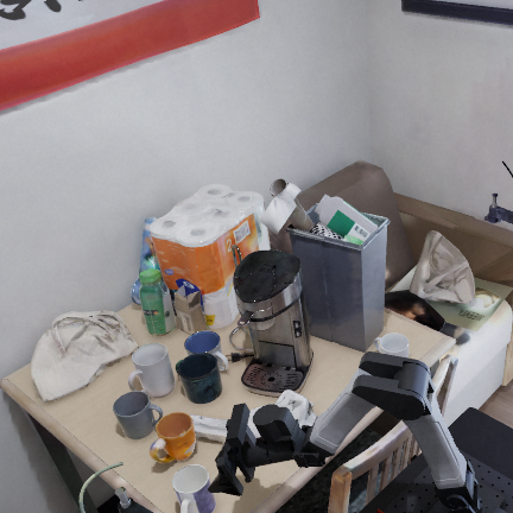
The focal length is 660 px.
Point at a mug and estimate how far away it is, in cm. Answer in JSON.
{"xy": [192, 499], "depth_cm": 137.8}
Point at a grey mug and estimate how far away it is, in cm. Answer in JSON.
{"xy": [130, 410], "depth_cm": 164.7}
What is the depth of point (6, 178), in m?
1.64
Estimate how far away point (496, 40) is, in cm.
210.9
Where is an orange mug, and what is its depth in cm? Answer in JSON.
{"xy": [173, 429], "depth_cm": 157.7}
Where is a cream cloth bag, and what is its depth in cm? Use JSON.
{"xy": [86, 336], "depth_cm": 181.1}
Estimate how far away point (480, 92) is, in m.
2.24
